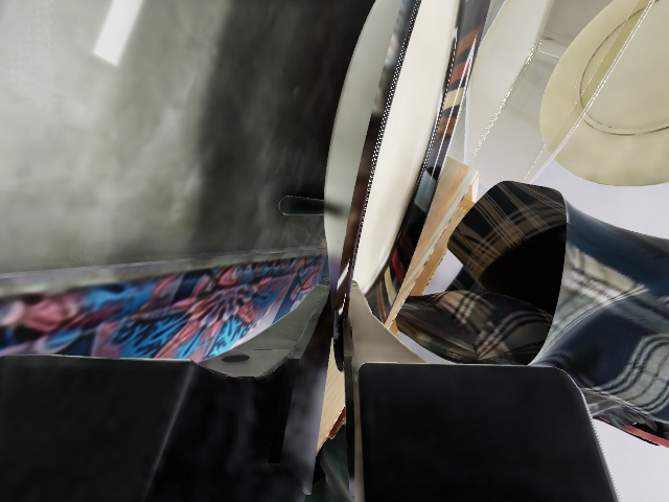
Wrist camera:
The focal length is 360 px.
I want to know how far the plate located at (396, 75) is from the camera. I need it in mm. 71
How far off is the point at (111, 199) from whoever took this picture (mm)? 95
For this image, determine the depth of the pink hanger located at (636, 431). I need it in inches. 20.3
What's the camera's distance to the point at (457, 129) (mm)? 417
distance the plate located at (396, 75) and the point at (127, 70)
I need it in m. 0.059
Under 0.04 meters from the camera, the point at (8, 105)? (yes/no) No.
